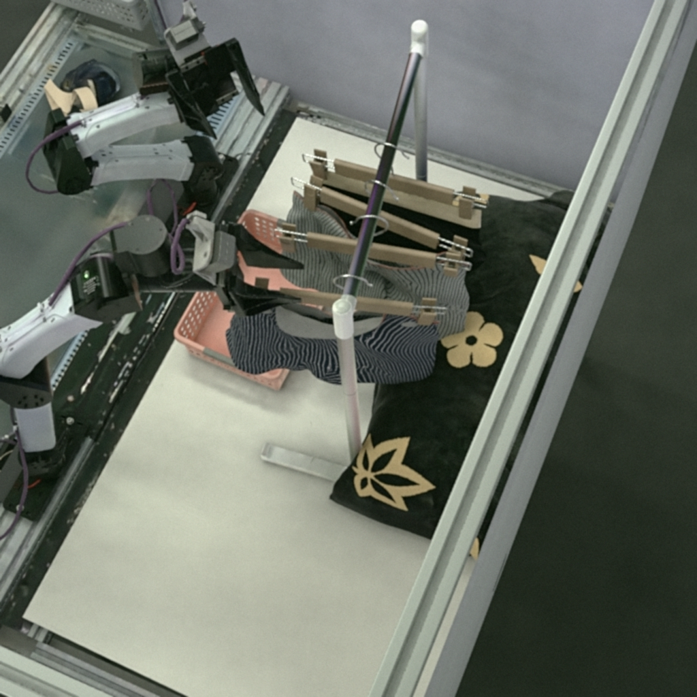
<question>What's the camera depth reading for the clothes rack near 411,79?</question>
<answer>Approximately 1.55 meters</answer>
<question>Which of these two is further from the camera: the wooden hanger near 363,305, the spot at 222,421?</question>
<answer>The spot at 222,421</answer>
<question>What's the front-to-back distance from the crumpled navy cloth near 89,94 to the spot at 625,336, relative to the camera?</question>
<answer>Approximately 0.62 meters</answer>
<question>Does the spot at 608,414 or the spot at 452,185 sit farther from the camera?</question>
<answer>The spot at 608,414</answer>
